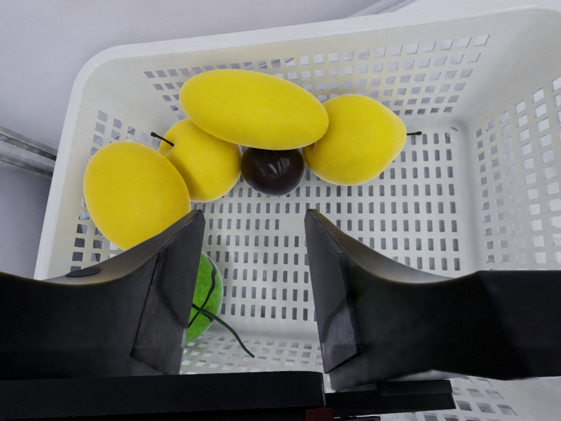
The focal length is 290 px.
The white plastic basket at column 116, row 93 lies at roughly 24.9 cm from the camera.
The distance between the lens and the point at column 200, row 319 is 22.2 cm.
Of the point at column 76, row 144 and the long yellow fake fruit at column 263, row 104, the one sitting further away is the point at column 76, row 144.
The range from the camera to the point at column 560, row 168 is 17.4 cm.
